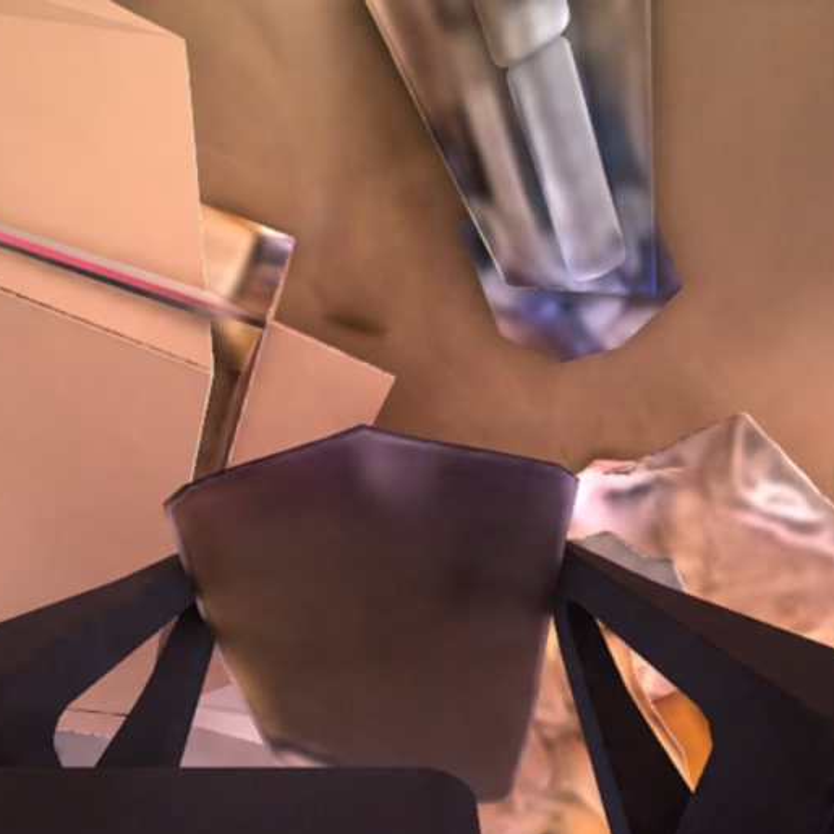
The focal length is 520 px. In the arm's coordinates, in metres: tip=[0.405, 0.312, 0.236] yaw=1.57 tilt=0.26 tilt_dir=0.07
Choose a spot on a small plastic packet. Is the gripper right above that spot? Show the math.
Small plastic packet: at (543, 80)
Where the gripper would land: (383, 279)
Error right in the picture ≈ 0.055 m
Error up in the picture ≈ 0.082 m
Picture right, in the arm's axes = (cos(yaw), sin(yaw)) = (cos(1.57), sin(1.57)) = (0.001, 1.000)
Picture up, in the arm's axes = (-sin(yaw), cos(yaw)) = (-1.000, 0.001)
Move = error right × picture right + error up × picture up = 0.055 × (0.001, 1.000) + 0.082 × (-1.000, 0.001) = (-0.082, 0.055) m
New position = tip + move = (0.405, 0.312) + (-0.082, 0.055) = (0.323, 0.367) m
Length of the move = √((-0.082)² + 0.055²) = 0.099 m
Lined up (within 0.02 m)? 0.099 ≥ 0.02, so no
